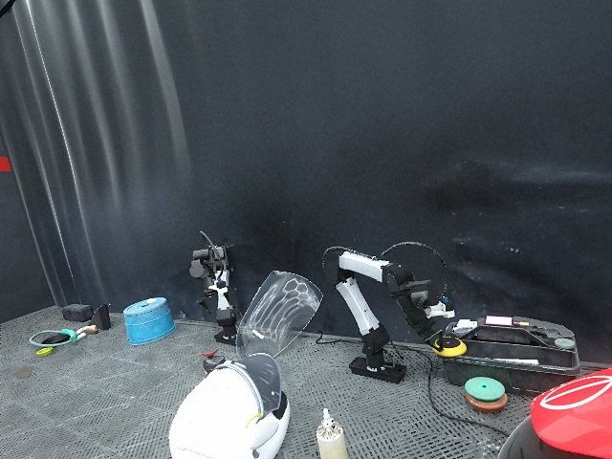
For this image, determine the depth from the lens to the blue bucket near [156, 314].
1.97 m
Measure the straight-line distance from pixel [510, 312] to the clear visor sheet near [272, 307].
0.94 m
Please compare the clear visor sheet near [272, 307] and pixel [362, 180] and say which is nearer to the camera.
pixel [362, 180]
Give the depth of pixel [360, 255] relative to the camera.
1.20 m
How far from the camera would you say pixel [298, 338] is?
1.68 m
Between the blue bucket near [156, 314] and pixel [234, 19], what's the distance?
1.53 m
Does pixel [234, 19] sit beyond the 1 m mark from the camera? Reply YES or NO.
YES
